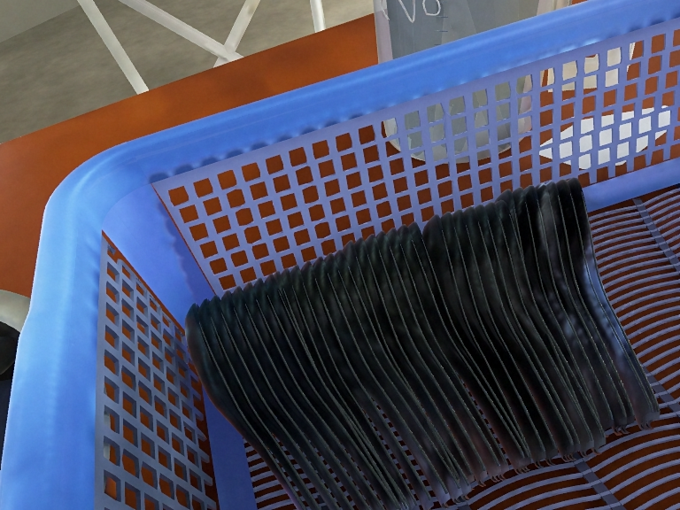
Question: Determine whether the blue basket at (77, 255) is positioned at a distance of less than 20 centimetres from the camera. (yes/no)
Answer: No.

Question: Depth estimate for pixel (573, 68), please. Tell me briefly.
Answer: About 46.9 centimetres from the camera.

Question: I'd like the distance from the camera to pixel (223, 52). Tell me briefly.
Answer: Estimated at 111.5 centimetres.

Question: please estimate depth for pixel (149, 405)
Tell me briefly.
Answer: I'd say 28.6 centimetres.

